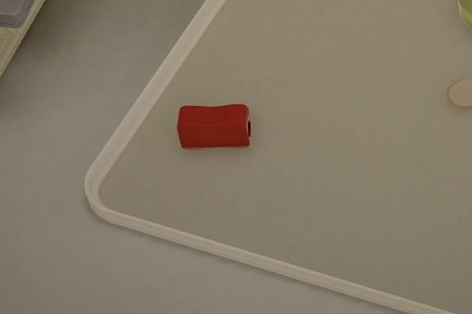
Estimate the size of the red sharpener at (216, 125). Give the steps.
Real size ≈ 3.6 cm
Edges: (176, 127), (251, 124)
Apparent size = √((251 − 176)² + (127 − 124)²) = 75 px
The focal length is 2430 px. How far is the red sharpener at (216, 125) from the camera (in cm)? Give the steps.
Depth = focal length × real size ÷ apparent size = 2430 × 3.6 ÷ 75 = 116.6 cm
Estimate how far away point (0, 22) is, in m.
1.142
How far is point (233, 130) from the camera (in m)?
1.153
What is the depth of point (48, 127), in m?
1.195
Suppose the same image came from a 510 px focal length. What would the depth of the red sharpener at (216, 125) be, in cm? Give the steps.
Depth = focal length × real size ÷ apparent size = 510 × 3.6 ÷ 75 = 24.5 cm
